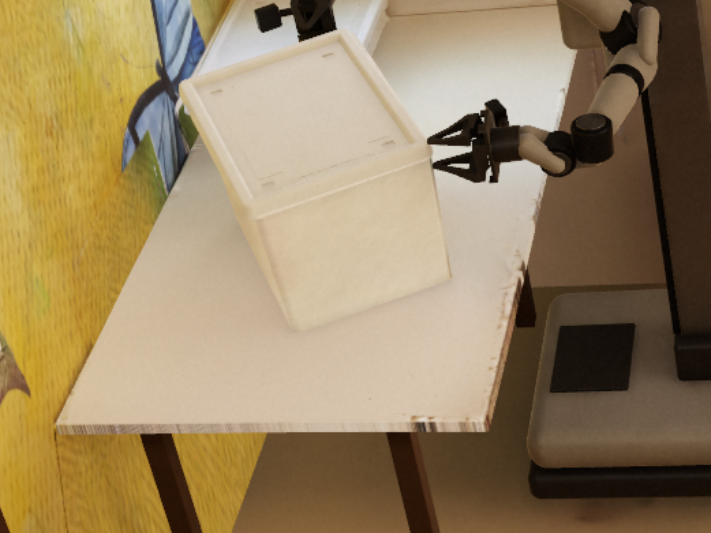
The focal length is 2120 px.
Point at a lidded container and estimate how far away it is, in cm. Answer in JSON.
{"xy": [289, 112], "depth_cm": 353.8}
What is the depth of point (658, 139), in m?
3.712
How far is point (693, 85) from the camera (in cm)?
363.3
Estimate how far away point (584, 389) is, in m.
4.014
